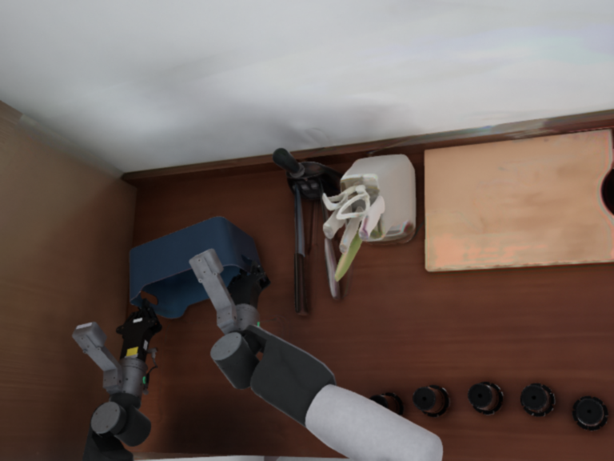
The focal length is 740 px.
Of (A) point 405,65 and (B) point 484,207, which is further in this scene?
(B) point 484,207

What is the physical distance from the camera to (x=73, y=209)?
1.485 m

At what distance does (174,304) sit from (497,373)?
68.1cm

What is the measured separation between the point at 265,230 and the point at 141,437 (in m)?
0.483

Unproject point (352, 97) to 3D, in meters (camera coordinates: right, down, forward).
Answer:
(0.078, -0.229, 1.276)

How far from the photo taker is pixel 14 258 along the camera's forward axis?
1321mm

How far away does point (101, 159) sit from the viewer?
1585 millimetres

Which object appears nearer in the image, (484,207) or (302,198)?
(484,207)

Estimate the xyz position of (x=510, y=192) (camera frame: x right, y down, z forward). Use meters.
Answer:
(0.374, -0.070, 1.362)

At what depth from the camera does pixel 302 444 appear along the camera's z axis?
1407 millimetres

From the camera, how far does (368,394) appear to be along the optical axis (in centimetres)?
138.6

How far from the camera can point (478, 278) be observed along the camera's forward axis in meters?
1.366

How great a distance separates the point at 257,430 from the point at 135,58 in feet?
2.430

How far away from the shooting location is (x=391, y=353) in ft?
4.560

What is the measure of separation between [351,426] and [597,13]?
2.180 feet

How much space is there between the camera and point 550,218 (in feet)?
4.343

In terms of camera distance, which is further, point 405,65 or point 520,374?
point 520,374
